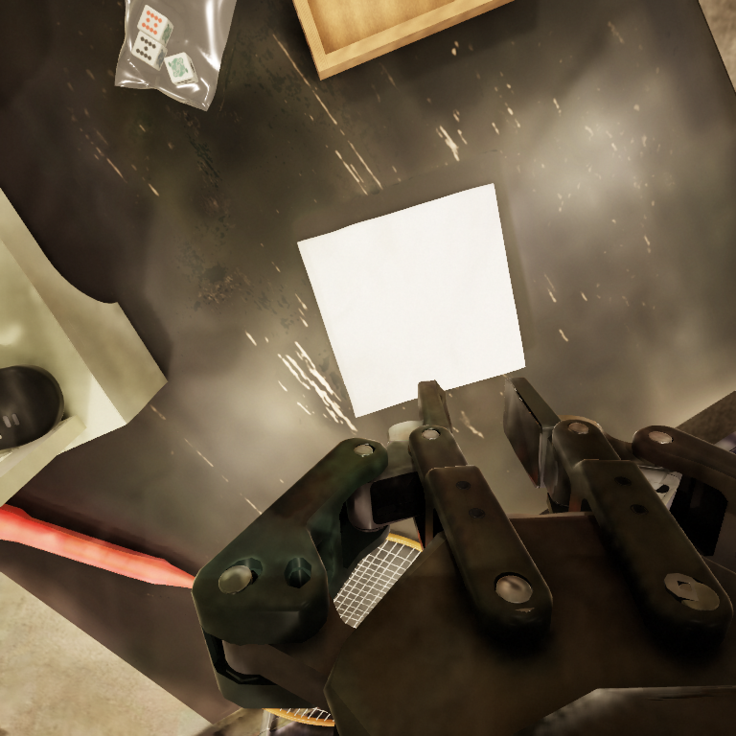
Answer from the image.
| the wooden tray wall at pixel (390, 35) distance along gripper axis | 9.0 in |
| forward gap from the jaw tips along the tool axis to point (358, 292) | 9.6 in |
| the wooden tray wall at pixel (390, 35) in-plane end effector correction | left by 0.9 in, up by 6.7 in |
| tool tip to the white paper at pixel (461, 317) along axis | 9.8 in |
| gripper-frame in-plane gripper move to the racket at pixel (56, 540) | left by 13.0 in, down by 9.3 in |
